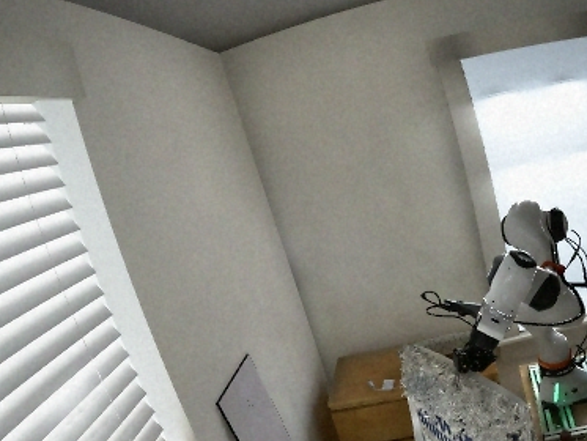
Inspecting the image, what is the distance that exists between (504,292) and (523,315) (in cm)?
63.6

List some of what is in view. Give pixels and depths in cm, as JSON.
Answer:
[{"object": "wooden furniture", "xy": [362, 419], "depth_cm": 205.7}]

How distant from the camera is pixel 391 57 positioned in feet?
7.508

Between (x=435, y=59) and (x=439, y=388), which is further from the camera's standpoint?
(x=435, y=59)

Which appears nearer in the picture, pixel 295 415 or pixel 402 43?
pixel 295 415

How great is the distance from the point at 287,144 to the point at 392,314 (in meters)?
1.041

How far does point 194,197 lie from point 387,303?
1287 millimetres

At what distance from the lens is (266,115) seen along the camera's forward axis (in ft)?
8.035

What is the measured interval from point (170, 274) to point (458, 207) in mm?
1553

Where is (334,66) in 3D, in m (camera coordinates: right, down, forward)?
(0.198, -0.765, 2.346)

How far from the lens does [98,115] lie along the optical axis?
4.044ft

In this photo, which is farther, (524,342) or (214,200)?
(524,342)

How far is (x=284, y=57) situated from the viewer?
7.809 ft

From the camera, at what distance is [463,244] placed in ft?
7.821

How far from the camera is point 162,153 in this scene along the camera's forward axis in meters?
1.543

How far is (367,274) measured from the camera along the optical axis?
2.502 metres

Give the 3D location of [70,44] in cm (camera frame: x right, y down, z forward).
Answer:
(-45.7, -37.8, 90.6)

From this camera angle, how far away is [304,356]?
7.754 feet
